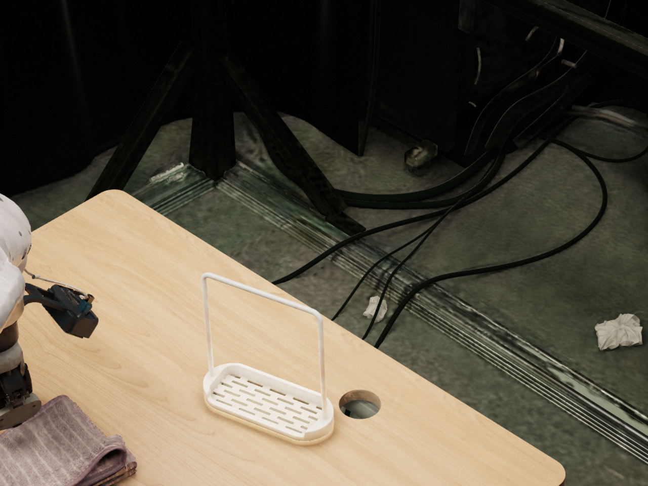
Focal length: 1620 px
From where the picture was taken, pixel (131,288) is about 207 centimetres away.
In this image, the depth of the white towel rack @ (253,401) is roughly 190 centimetres.
The crumpled tissue @ (616,333) is at a depth of 291 centimetres.
Pixel (0,10) lies at roughly 309 centimetres from the camera.
The camera sees pixel (567,95) at a depth of 341 centimetres.
Taking depth into account, the white towel rack @ (253,401) and pixel (131,288) are 27 centimetres apart.
For pixel (290,140) versus pixel (84,204), closer to the camera is pixel (84,204).
A string stretched from pixel (0,10) to the crumpled tissue @ (616,333) would measure 131 centimetres.
